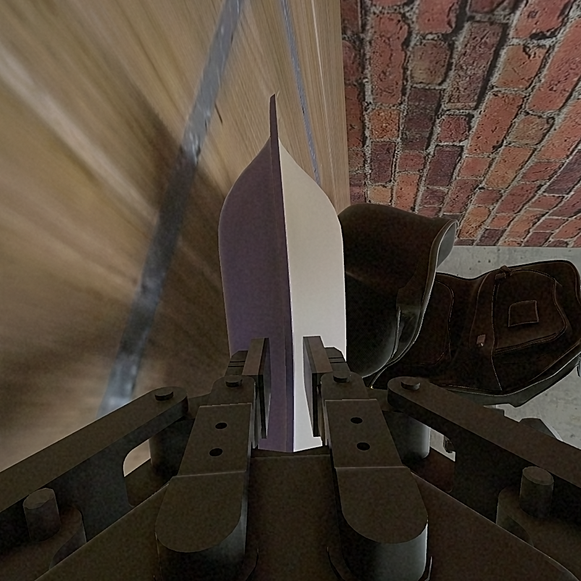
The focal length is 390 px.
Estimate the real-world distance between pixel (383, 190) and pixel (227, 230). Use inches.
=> 39.0
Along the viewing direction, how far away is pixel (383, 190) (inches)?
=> 42.9
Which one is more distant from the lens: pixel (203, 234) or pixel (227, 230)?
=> pixel (203, 234)
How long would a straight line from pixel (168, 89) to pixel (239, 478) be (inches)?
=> 6.6
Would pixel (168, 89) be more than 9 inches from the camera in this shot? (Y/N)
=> N
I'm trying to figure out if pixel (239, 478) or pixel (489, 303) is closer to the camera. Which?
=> pixel (239, 478)
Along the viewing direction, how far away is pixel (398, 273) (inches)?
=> 18.1
